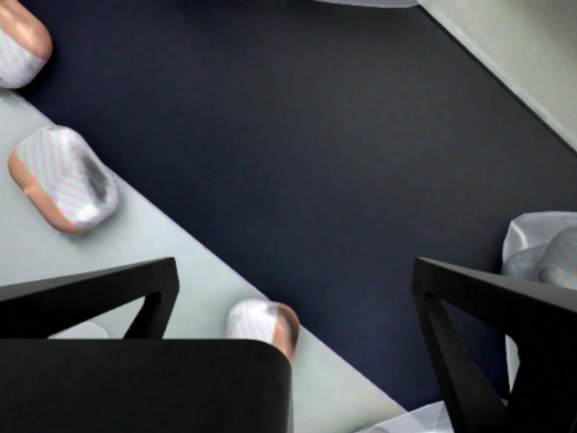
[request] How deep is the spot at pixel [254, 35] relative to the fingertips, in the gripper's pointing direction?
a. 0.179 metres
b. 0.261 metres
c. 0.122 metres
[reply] c
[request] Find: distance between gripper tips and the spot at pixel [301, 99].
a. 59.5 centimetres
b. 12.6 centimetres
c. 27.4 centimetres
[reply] b
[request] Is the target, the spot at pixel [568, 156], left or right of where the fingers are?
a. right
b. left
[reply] a
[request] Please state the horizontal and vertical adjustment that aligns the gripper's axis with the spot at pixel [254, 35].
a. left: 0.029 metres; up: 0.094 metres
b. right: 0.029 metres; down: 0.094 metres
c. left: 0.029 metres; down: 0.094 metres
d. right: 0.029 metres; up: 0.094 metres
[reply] a
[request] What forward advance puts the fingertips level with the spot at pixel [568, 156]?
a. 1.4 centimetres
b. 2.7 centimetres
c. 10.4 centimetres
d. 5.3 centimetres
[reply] c
